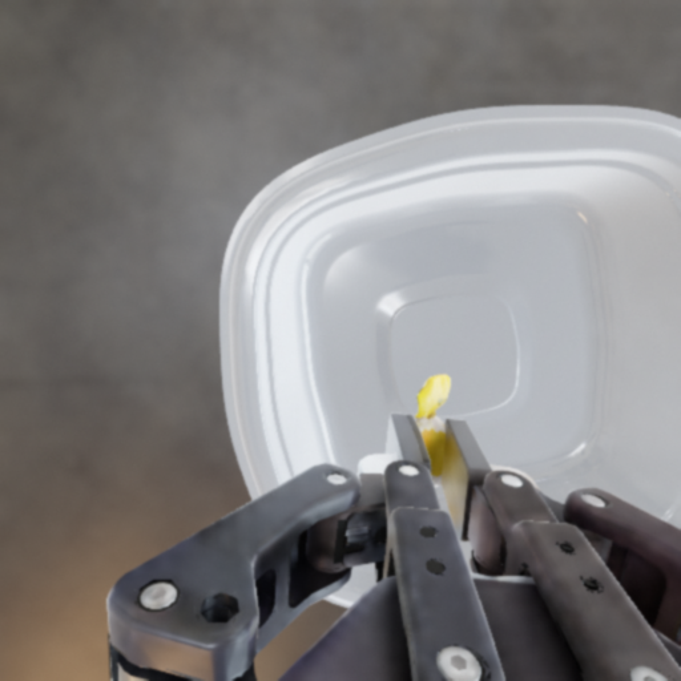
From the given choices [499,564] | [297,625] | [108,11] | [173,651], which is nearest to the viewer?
[173,651]

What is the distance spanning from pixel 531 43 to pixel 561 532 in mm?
175

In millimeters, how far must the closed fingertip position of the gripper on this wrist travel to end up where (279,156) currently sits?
125

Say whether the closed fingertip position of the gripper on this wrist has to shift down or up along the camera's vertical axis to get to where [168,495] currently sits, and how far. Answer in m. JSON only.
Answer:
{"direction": "down", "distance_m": 0.040}

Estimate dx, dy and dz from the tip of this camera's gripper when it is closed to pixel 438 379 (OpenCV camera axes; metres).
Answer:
(0.002, -0.022, -0.011)

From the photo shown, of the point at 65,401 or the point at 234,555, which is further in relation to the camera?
the point at 65,401

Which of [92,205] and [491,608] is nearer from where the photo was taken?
[491,608]

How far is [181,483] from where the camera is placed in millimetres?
231

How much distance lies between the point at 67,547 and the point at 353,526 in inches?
7.97

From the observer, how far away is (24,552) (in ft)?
0.801

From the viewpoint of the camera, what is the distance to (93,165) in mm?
198

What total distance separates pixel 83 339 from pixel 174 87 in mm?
114

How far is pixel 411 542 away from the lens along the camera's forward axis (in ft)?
0.278

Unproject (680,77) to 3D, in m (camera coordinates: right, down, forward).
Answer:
(0.128, -0.099, 0.181)

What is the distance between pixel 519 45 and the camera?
0.181 m

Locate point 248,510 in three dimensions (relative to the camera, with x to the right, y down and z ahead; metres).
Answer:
(-0.019, 0.034, 0.097)

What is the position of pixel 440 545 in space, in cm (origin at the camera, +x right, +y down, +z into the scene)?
(1.8, 3.6, 8.4)

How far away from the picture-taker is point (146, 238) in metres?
0.204

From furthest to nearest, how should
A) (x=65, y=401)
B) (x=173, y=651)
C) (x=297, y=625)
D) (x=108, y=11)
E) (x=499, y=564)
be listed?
(x=297, y=625)
(x=65, y=401)
(x=108, y=11)
(x=499, y=564)
(x=173, y=651)

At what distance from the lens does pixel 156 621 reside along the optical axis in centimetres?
6.9

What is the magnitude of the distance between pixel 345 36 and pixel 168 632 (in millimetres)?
196

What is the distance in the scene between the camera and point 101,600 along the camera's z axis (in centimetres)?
24.9

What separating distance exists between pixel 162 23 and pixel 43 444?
192mm

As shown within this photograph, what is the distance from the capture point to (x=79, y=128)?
19.5 cm

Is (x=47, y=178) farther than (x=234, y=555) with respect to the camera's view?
Yes

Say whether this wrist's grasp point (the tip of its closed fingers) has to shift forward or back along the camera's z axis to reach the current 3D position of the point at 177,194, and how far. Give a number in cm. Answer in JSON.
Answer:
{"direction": "forward", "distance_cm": 3.5}

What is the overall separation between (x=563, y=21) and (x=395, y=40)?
6.2 cm
